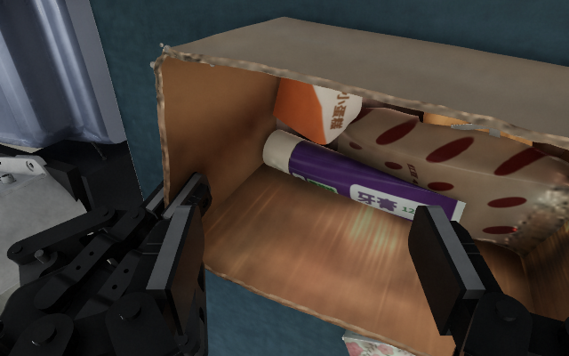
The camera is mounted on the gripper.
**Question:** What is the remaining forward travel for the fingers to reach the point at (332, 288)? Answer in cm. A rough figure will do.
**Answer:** 4 centimeters.

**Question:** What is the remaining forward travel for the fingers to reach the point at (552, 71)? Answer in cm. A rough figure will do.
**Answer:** 12 centimeters.

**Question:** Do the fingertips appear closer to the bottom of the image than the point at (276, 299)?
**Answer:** No.

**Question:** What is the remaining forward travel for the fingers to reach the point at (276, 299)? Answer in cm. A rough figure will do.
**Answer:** 4 centimeters.

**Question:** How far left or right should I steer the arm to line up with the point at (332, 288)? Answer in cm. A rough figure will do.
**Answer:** Right 2 centimeters.

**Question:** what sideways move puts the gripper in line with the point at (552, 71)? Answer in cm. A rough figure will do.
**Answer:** Right 15 centimeters.

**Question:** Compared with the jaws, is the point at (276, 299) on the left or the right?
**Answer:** Left.

